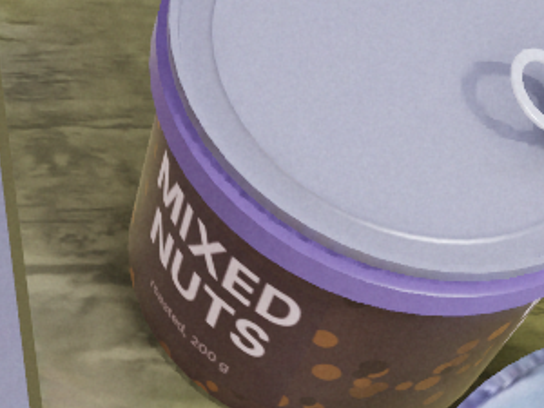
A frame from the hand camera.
depth of point (372, 252): 0.289 metres.
point (240, 180)–point (439, 53) distance: 0.055 metres.
camera-to-point (240, 180) distance: 0.294 metres.
camera-to-point (147, 254) distance: 0.351 metres.
point (372, 385) observed depth: 0.335 metres.
point (347, 176) depth value: 0.301 metres.
depth of point (439, 53): 0.324 metres.
